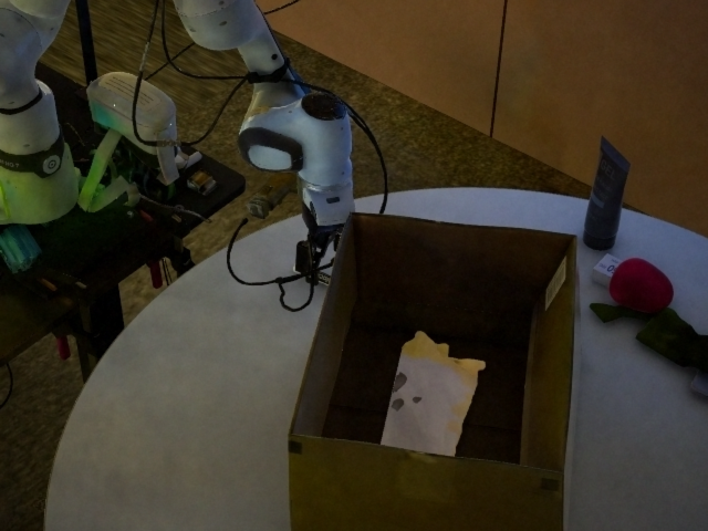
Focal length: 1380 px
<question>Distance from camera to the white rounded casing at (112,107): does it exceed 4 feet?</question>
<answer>Yes.</answer>
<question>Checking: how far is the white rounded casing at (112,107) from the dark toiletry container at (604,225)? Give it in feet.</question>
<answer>2.9</answer>
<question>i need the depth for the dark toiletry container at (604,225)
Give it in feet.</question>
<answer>7.9</answer>
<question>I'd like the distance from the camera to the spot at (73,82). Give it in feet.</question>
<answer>9.1</answer>
